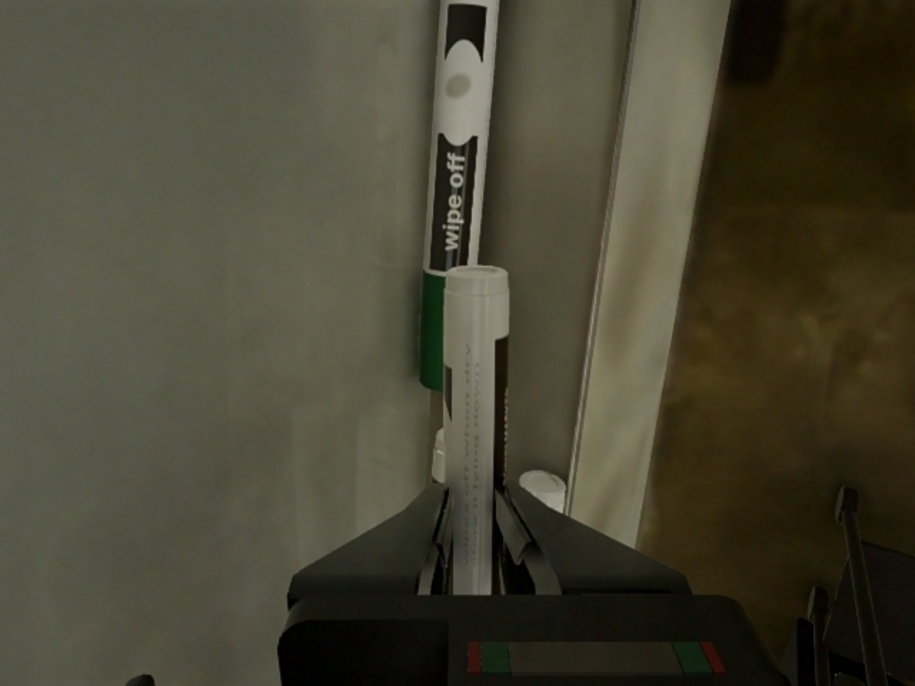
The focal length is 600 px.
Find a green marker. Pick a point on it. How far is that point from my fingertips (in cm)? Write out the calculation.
Where the fingertips would meet: pixel (475, 507), depth ≈ 17.2 cm
Green marker: pixel (449, 132), depth ≈ 17.6 cm
Ahead = object depth − fingertip depth = 17.6 − 17.2 = 0.4 cm
Right of the fingertips ≈ -0.7 cm
Down from the fingertips ≈ -10.9 cm
Straight-line distance = √(ahead² + right² + down²) = √(0.4² + (-0.7)² + (-10.9)²) = 10.9 cm
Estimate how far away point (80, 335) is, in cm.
10.3
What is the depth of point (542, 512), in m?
0.13
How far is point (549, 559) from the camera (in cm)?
10.4
